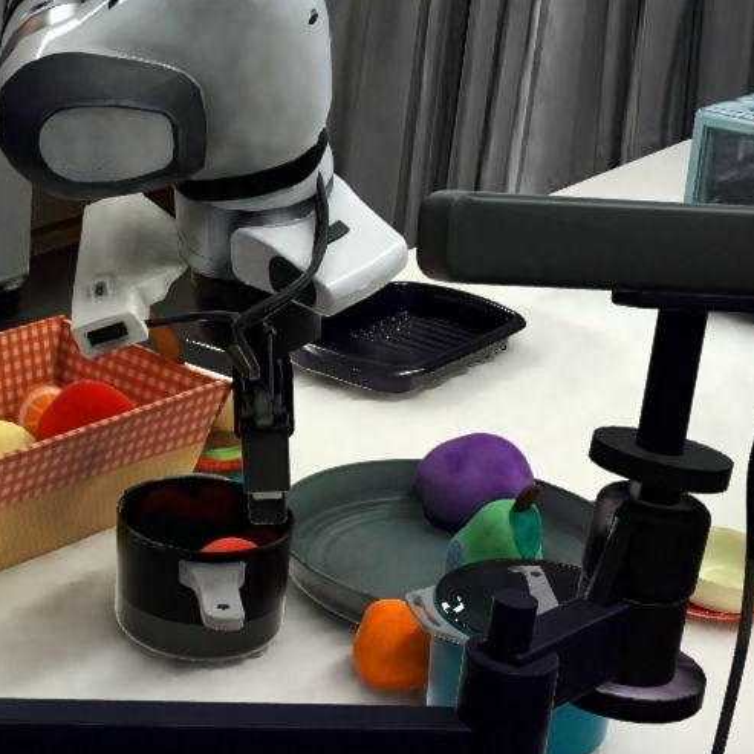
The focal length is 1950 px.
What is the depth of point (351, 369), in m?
1.690
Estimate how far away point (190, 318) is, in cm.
103.7
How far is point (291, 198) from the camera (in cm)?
102.6
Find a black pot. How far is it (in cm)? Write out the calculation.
Position in the image: (165, 592)
Edges: (116, 565), (288, 568)
Span in pixels = √((288 - 116)² + (568 - 565)²) = 172 px
True span ≈ 10.8 cm
Distance = focal length × true span / span in pixels = 1950 × 10.8 / 172 = 122.4 cm
